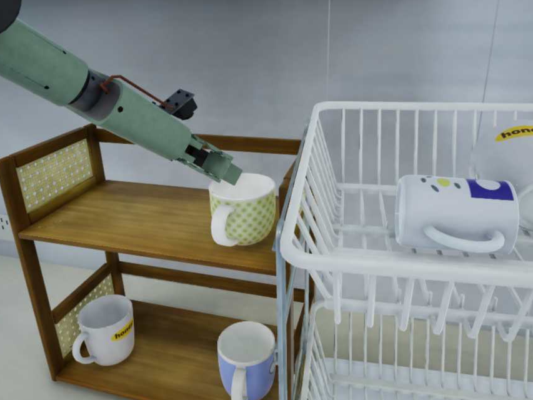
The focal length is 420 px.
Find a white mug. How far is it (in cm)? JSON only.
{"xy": [438, 215], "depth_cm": 33.8}
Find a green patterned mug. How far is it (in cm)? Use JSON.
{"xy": [239, 225], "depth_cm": 50.7}
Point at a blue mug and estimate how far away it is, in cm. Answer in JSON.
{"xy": [256, 351], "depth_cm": 67.2}
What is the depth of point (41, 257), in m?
1.014
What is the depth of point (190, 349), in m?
0.722
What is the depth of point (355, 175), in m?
0.730
